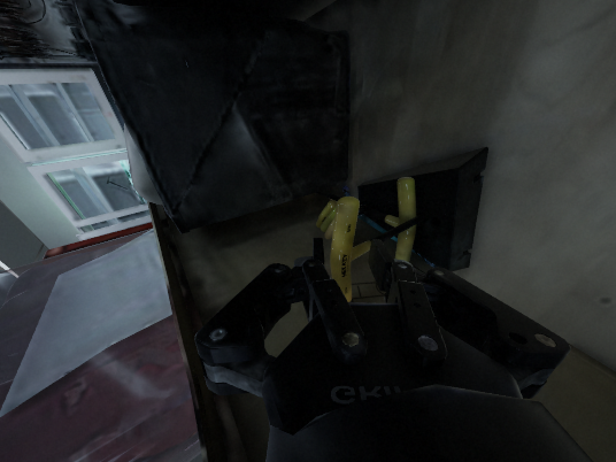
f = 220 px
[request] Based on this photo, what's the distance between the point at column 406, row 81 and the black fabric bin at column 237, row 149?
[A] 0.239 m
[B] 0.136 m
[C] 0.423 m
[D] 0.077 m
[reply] A
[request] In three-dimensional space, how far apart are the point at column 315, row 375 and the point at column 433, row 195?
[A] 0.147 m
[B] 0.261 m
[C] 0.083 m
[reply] B
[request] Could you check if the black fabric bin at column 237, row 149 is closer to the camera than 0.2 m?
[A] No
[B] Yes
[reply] A
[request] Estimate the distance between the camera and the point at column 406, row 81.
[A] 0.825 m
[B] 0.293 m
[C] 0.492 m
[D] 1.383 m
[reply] B
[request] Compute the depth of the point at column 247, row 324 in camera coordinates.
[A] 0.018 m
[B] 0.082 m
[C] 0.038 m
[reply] B
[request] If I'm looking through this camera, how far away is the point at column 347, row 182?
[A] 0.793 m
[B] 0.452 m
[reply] B
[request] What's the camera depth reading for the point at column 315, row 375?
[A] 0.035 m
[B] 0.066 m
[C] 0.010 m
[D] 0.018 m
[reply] B
